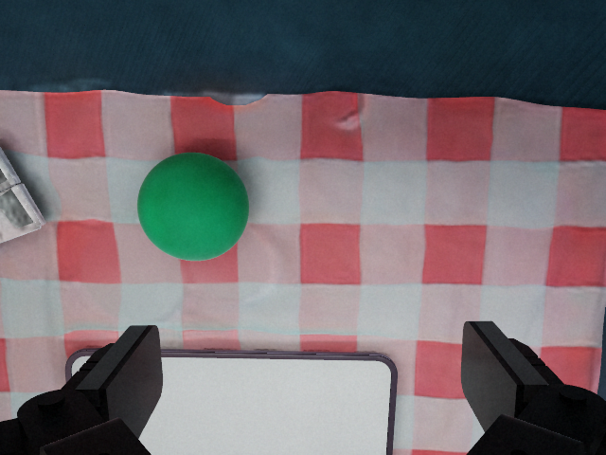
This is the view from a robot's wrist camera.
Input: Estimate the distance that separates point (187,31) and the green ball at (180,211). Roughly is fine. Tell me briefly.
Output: Measured in 3D, the distance from point (187,31) to the green ball at (180,211) is 12 cm.
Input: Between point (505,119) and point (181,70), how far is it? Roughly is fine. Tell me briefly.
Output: The actual distance between point (181,70) and point (505,119) is close to 20 cm.
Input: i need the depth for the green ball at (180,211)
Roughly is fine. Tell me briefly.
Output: The green ball at (180,211) is at a depth of 27 cm.
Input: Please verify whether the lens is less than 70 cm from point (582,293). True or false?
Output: True.
